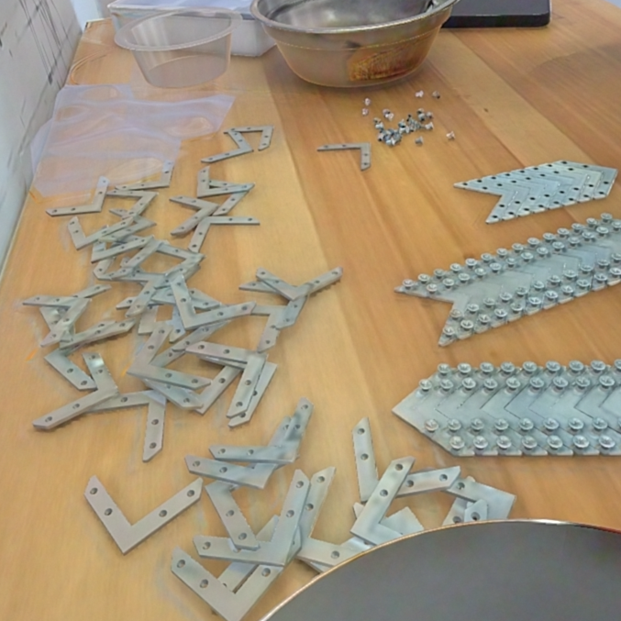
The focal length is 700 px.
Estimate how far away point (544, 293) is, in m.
0.380
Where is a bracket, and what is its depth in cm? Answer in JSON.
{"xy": [520, 297], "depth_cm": 38.0}
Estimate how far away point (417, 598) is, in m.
0.159
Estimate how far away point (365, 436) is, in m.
0.313
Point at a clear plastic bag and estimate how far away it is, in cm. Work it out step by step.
Pixel: (114, 132)
Opposite edges: (30, 144), (227, 112)
Size in pixels = sqrt((227 - 30)^2 + (144 - 112)^2) = 200 px
True size ≈ 16.7 cm
Depth = focal length * true size / size in pixels = 700 * 16.7 / 200 = 58.5 cm
